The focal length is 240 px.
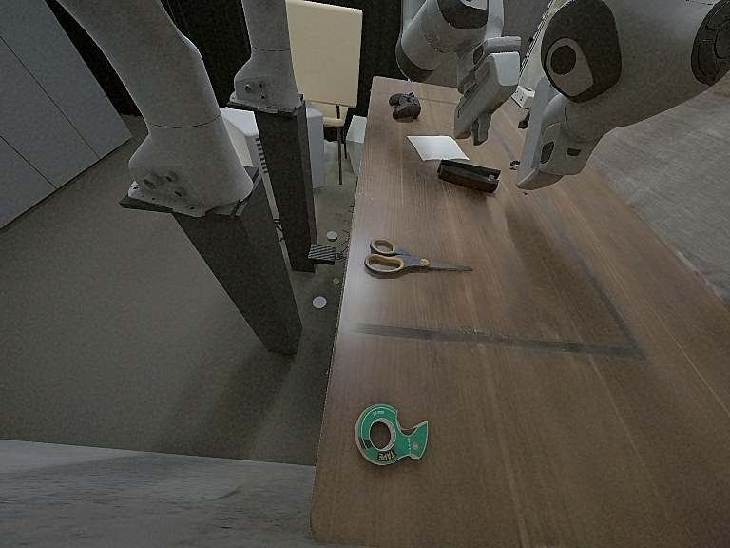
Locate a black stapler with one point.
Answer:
(465,179)

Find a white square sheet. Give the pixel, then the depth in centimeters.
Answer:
(446,149), 72.3 centimeters

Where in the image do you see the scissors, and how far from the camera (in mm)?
(411, 261), 426 mm

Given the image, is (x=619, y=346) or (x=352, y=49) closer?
(x=619, y=346)

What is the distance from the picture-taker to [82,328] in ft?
3.71

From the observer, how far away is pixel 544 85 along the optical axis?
0.43 meters

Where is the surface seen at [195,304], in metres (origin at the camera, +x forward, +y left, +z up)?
(1.259, 0.908, -0.165)

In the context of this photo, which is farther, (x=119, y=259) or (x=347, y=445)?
(x=119, y=259)

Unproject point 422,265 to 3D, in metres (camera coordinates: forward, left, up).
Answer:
(0.423, -0.103, 0.015)

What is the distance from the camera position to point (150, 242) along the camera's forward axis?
57.99 inches

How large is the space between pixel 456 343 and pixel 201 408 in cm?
114.0

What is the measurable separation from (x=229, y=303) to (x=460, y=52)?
1.38m

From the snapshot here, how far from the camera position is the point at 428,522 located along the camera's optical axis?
0.774 ft

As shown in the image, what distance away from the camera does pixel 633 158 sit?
0.65 metres

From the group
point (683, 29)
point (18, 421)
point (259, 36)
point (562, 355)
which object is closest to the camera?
point (683, 29)

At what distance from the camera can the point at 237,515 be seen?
0.28 m

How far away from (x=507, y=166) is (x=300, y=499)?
92.7 cm

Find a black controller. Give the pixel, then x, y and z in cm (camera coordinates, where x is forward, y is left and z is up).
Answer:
[407, 101], at (81.6, -14.7, 59.8)

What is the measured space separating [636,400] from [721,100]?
0.67m

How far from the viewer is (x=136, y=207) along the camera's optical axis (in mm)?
446

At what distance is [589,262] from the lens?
0.49 meters
